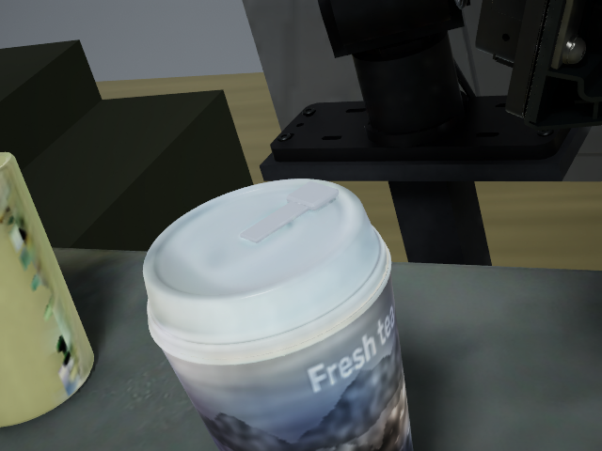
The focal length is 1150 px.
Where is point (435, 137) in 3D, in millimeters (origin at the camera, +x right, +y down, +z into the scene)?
(85, -55, 727)

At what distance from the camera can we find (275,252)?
38.3cm

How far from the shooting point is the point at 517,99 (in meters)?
0.313

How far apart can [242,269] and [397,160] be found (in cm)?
37.3

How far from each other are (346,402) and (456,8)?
0.371 meters

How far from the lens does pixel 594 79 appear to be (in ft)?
1.012

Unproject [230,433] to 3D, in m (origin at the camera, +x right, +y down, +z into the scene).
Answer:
(-0.024, 0.072, 0.396)

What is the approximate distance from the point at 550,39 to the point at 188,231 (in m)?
0.164

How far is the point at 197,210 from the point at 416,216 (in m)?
0.371

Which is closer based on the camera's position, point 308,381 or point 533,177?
point 308,381

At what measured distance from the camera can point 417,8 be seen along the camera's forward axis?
2.200 ft

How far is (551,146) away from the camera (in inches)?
27.10

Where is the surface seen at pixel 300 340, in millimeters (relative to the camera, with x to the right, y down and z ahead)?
(0, 37, 367)

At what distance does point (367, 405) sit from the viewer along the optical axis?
1.290 ft

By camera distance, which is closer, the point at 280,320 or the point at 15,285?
the point at 280,320

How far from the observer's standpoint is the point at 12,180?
1.856 feet

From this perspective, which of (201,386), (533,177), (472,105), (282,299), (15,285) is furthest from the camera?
(472,105)

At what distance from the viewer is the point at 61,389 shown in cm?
60.0

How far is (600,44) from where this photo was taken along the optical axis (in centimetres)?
31.1

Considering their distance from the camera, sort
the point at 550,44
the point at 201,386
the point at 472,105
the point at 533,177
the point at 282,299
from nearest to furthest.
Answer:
the point at 550,44 < the point at 282,299 < the point at 201,386 < the point at 533,177 < the point at 472,105

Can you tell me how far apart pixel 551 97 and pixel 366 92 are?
0.418 meters
